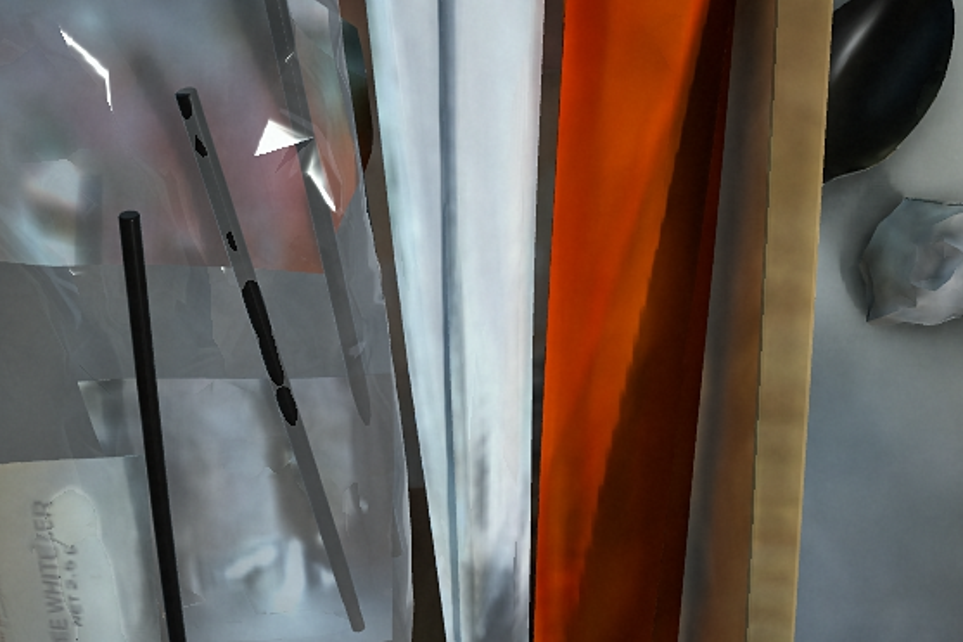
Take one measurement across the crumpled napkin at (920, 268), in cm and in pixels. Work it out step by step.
Physical size ≈ 5.9 cm
Edge pixels: (920, 199), (920, 323)
Apparent size = 323 - 199 = 124 px
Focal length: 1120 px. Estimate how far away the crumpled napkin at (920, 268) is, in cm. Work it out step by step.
Depth = focal length × physical size / apparent size = 1120 × 5.9 / 124 = 53.3 cm
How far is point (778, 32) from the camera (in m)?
0.152
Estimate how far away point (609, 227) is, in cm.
17.3
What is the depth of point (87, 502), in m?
0.204
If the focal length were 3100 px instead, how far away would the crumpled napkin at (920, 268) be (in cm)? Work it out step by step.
Depth = focal length × physical size / apparent size = 3100 × 5.9 / 124 = 147.5 cm
